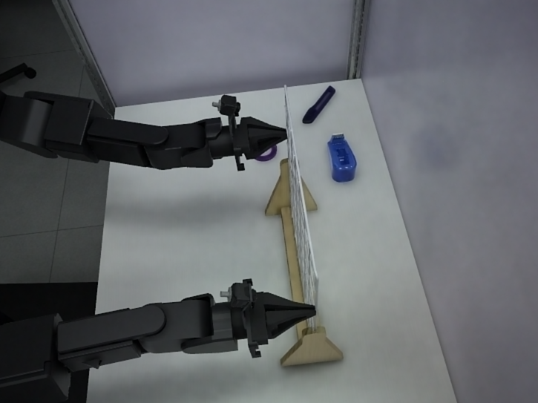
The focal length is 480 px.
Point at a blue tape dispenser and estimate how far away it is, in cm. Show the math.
Position in the image: (343, 156)
Opposite edges: (338, 133), (346, 181)
Apparent span = √((346 - 338)² + (181 - 133)²) = 49 px
Real span ≈ 12.4 cm
Depth = focal length × real span / apparent span = 480 × 12.4 / 49 = 121.5 cm
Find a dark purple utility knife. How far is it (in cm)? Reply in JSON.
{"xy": [307, 119], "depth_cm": 126.7}
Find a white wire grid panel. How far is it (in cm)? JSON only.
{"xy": [309, 269], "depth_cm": 69.3}
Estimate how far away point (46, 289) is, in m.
1.638
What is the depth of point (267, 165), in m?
1.210
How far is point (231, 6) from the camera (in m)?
1.162
